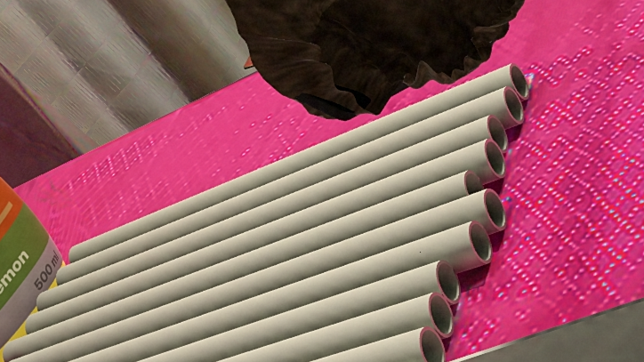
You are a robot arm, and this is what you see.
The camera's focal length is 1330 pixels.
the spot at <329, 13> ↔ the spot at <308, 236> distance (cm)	29.6
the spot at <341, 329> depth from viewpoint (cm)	51.1
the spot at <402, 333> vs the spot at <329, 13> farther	spot at <402, 333>
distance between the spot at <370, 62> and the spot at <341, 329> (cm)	23.0
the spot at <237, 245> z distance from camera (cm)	62.4
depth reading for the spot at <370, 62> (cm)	29.7
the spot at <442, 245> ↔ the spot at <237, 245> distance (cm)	13.7
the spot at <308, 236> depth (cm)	58.7
